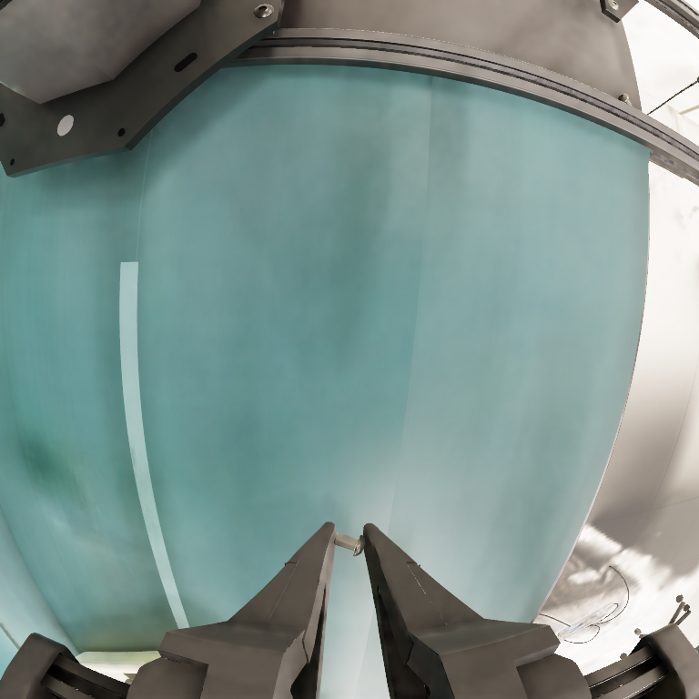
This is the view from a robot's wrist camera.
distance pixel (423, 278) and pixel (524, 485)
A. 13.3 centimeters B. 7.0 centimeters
A
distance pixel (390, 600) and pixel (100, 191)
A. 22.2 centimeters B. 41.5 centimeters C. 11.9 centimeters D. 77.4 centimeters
A
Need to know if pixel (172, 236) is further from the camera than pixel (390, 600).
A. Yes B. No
A
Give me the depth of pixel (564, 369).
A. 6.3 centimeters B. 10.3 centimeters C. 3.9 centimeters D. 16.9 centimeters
D
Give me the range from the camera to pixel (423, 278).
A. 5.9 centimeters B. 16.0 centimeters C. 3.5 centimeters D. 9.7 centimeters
B
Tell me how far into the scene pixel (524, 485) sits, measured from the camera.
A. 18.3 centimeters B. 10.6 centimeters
A
